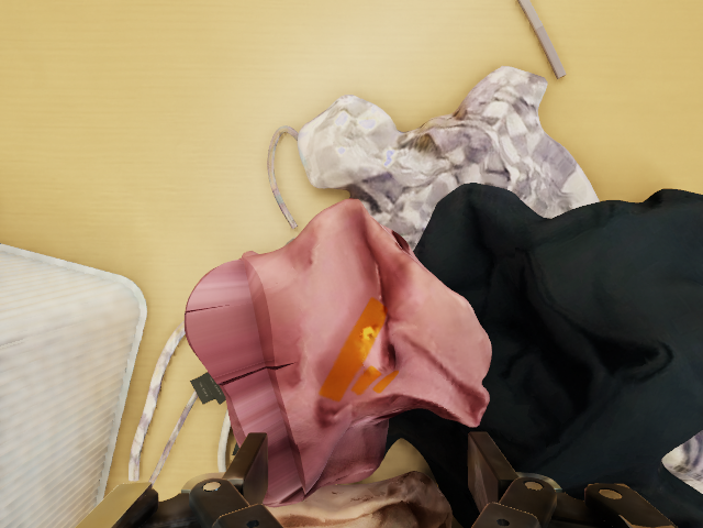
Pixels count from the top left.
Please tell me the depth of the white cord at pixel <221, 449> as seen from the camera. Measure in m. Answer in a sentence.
Seen from the camera, the white cord at pixel <221, 449> lies at a depth of 0.318 m.
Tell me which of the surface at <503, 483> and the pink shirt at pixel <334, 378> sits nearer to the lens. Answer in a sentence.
Between the surface at <503, 483> and the pink shirt at pixel <334, 378>, the lens is nearest to the surface at <503, 483>.
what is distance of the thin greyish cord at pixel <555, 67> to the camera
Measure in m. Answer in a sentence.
The camera is separated from the thin greyish cord at pixel <555, 67> by 0.311 m.
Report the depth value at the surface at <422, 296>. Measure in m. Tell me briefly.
The surface at <422, 296> sits 0.215 m from the camera.
